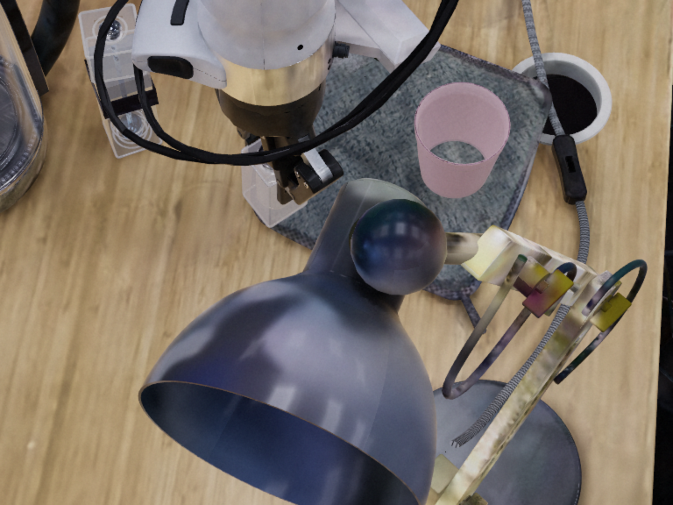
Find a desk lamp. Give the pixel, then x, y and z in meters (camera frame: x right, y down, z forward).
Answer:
[329, 366], at (-0.003, 0.052, 0.711)

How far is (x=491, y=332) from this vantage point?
4.063 ft

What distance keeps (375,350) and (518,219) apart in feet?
1.88

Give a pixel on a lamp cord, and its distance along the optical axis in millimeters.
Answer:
(566, 172), 1285 millimeters

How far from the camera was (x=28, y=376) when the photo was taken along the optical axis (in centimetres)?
122.0

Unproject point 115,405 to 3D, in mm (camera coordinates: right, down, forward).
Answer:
(-172, 119, 1210)

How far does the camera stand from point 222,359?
0.72 metres

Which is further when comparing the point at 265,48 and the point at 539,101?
the point at 539,101

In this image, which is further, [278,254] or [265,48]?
[278,254]

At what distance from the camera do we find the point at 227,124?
1.32m

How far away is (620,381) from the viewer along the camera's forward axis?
122.0 cm

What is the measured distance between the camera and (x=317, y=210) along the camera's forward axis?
50.36 inches

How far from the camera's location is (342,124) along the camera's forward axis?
97.6 cm

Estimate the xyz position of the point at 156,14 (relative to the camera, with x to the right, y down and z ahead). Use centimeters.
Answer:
(-11.8, -15.6, 101.8)

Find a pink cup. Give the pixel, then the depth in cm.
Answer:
[463, 110], 126.9 cm

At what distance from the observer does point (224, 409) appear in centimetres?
83.1

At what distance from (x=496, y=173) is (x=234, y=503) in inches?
13.70

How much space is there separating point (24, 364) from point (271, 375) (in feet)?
1.85

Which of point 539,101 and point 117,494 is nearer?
point 117,494

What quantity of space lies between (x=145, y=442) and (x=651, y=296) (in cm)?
42.0
